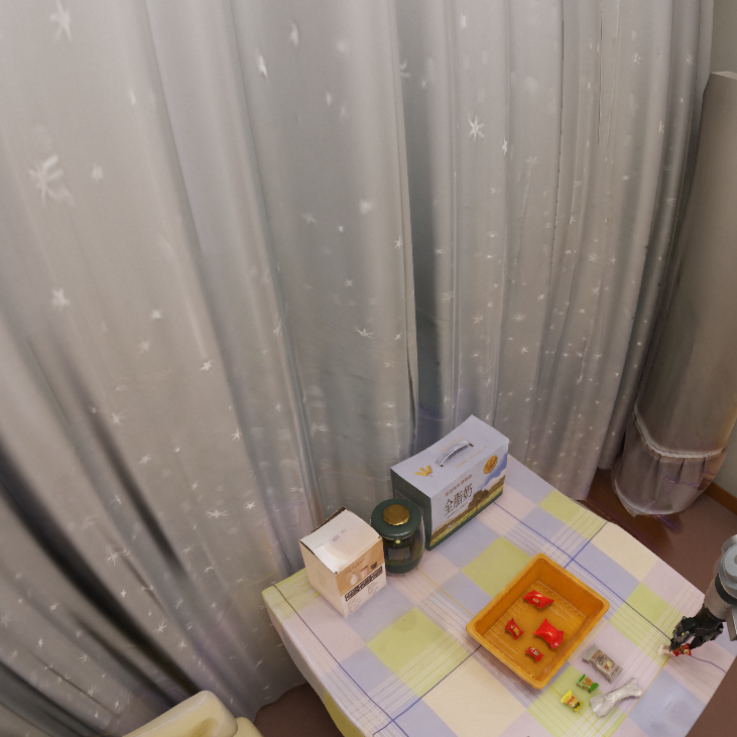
- How far apart are the milk carton box at (475, 451) and the orange plastic tray at (566, 611) in real space, point to point?
- 0.416 meters.
- How far apart are pixel (647, 341) and pixel (118, 77) in real space, point to point?
- 1.896 meters.
- How far apart are pixel (405, 493) and pixel (229, 280) in real space, point to point?
- 0.616 meters.
- How far apart are pixel (647, 210) and pixel (473, 566) in real space, point to point?
- 1.139 meters.
- From the camera, how far is the milk carton box at (475, 451)?
- 1.180 meters.
- closer to camera: pixel (118, 77) or the orange plastic tray at (566, 611)?
- Pixel (118, 77).
- Which is farther out, pixel (647, 341) or pixel (26, 373)?
- Pixel (647, 341).
- 3 meters: is pixel (647, 210) farther than that from the camera?
- No.
